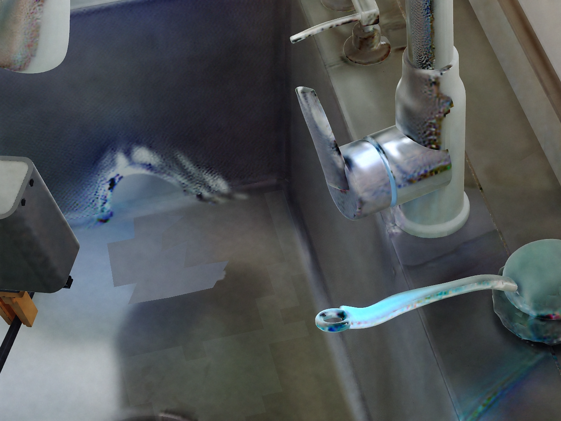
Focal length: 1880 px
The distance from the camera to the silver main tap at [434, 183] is 1.17 m.
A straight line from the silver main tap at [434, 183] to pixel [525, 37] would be 0.16 m long.
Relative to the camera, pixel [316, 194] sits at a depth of 1.44 m.
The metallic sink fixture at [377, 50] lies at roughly 1.33 m from the camera.
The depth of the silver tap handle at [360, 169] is 1.14 m.
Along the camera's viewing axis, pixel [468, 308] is 1.17 m out.
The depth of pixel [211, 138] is 1.51 m.
